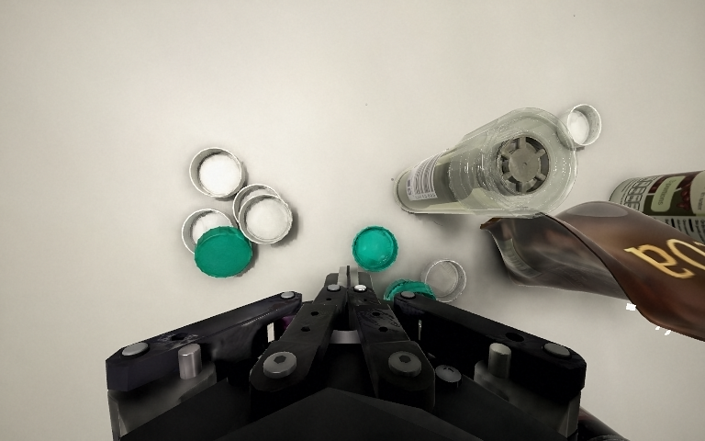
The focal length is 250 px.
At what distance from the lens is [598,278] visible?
0.595 feet

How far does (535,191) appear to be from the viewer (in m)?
0.111

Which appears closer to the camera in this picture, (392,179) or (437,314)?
(437,314)

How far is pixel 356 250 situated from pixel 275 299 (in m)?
0.135

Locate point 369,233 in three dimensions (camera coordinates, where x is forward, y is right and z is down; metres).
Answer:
(0.232, 0.015, 0.012)

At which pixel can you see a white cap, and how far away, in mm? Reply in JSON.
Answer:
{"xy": [265, 209], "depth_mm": 206}

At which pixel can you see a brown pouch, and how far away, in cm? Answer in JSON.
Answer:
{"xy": [611, 258], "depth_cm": 11.0}

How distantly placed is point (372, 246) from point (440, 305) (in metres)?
0.140

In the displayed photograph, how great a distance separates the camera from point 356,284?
0.400 ft

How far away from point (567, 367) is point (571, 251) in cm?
11.2

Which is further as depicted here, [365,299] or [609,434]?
[609,434]

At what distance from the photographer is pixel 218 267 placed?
199mm

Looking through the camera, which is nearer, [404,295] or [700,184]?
[404,295]

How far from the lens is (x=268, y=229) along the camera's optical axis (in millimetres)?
207

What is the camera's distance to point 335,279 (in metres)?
0.137

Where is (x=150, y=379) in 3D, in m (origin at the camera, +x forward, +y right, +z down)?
(0.065, -0.052, 0.041)

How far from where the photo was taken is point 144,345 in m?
0.067

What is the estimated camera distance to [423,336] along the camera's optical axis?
0.339 feet

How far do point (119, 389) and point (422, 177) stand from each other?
0.538 ft

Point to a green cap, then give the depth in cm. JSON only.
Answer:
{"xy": [382, 253], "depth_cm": 23.3}
